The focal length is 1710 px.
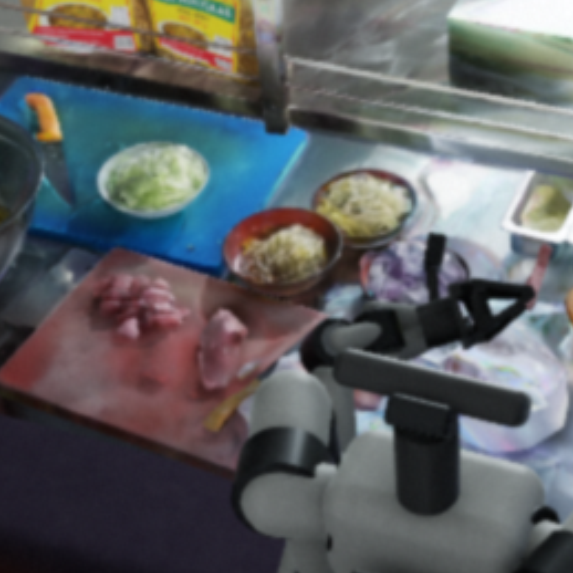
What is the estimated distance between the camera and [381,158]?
2.784 meters

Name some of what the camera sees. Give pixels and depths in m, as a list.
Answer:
- large rectangular box [545,36]: 1.975 m
- red cutting board [151,368]: 2.420 m

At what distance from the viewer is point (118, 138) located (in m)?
2.834

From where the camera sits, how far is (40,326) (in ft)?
8.209

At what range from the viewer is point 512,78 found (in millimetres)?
2033

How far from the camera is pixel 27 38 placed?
7.266 feet

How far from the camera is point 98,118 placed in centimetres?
288.0

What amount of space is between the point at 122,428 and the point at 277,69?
59.3 centimetres

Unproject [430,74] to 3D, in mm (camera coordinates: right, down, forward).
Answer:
(177, -261, 2088)

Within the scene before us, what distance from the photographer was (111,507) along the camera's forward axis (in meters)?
3.024

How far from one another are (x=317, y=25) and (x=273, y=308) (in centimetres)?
48.1

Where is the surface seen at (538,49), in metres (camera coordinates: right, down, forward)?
(0.297, -0.279, 1.991)

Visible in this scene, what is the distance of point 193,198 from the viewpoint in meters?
2.626

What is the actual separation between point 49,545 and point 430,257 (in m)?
1.152
